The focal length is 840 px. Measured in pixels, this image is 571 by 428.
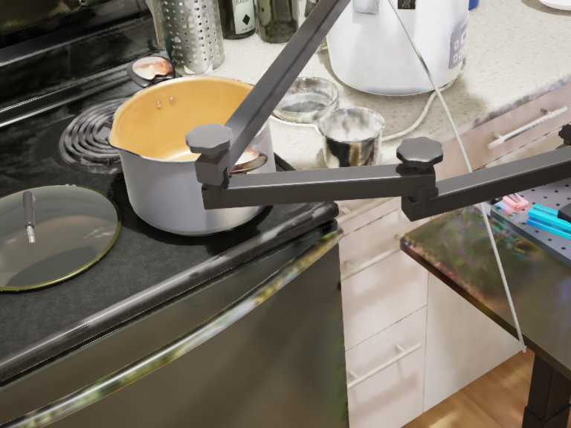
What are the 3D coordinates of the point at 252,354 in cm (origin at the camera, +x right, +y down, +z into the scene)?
(-5.1, 21.9, 131.2)

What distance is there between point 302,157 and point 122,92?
1.283 ft

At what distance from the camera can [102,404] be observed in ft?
3.860

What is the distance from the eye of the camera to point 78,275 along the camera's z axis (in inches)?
46.21

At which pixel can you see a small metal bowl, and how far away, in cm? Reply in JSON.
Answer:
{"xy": [357, 127], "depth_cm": 139.4}

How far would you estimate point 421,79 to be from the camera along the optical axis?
1.514 metres

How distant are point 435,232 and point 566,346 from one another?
289mm

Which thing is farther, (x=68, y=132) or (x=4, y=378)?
(x=68, y=132)

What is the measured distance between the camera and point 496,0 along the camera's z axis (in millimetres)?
1841

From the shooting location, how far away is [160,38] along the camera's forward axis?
175.5 cm

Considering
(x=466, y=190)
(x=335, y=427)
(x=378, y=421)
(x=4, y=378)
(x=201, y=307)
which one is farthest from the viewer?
(x=378, y=421)

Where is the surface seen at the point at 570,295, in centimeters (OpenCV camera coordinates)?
(40.2, 11.5, 118.8)

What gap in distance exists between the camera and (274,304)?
128.4 centimetres

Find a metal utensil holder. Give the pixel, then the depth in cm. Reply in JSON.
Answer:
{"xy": [216, 59], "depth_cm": 168.0}

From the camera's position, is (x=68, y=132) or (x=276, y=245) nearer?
(x=276, y=245)

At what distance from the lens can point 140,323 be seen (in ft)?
3.753

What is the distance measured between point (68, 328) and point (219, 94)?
16.94 inches

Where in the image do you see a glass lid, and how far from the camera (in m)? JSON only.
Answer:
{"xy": [60, 215], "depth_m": 1.230}

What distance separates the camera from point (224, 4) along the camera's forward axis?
172.8 centimetres

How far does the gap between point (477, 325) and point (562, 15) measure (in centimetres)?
70.4
